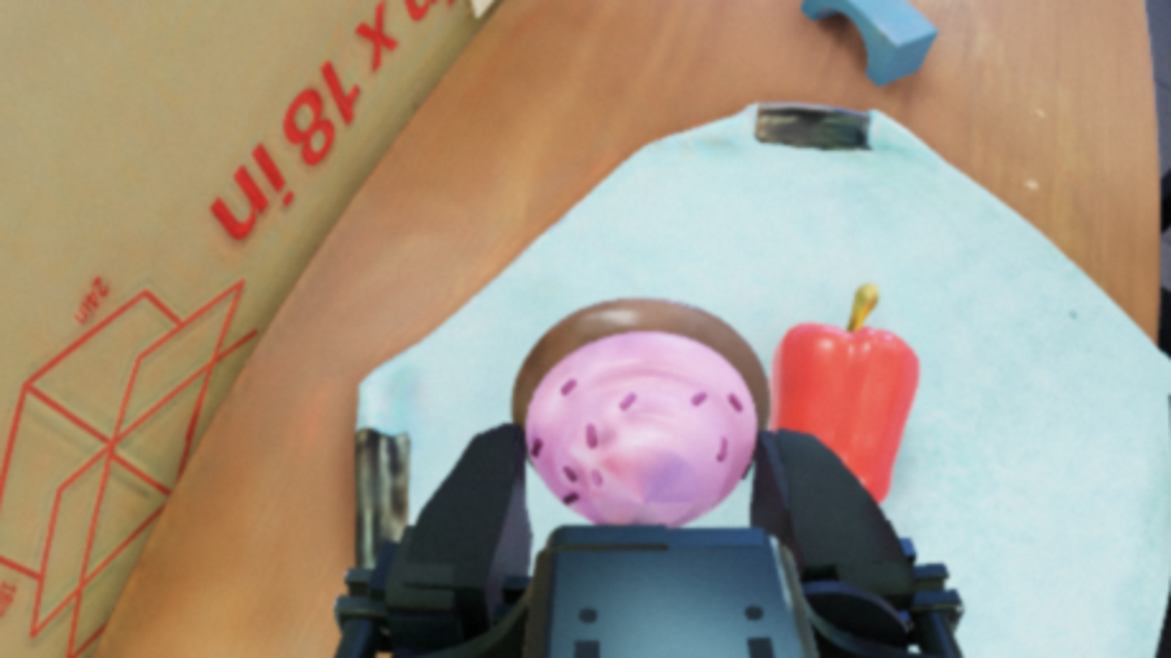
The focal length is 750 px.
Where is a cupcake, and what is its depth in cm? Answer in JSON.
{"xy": [662, 378], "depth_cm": 13.4}
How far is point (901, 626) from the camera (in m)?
0.096
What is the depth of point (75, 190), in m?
0.169
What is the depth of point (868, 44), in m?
0.310
